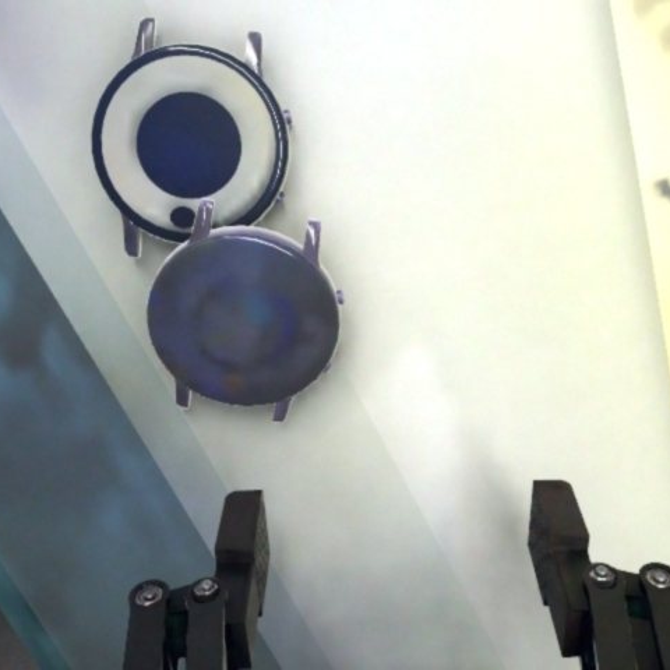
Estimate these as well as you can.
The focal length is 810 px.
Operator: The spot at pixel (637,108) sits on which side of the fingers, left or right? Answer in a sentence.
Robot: The side of the gripper that the spot at pixel (637,108) is on is the right.
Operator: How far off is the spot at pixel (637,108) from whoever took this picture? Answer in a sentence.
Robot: In camera coordinates, the spot at pixel (637,108) has a depth of 8.0 inches.
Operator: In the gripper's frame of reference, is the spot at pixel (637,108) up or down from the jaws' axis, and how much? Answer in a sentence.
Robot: The up/down move of the end effector in its own frame that lines it up with the spot at pixel (637,108) is 2.8 inches up.
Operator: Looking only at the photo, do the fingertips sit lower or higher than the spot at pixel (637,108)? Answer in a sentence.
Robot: In the photo, the fingertips appear lower than the spot at pixel (637,108).
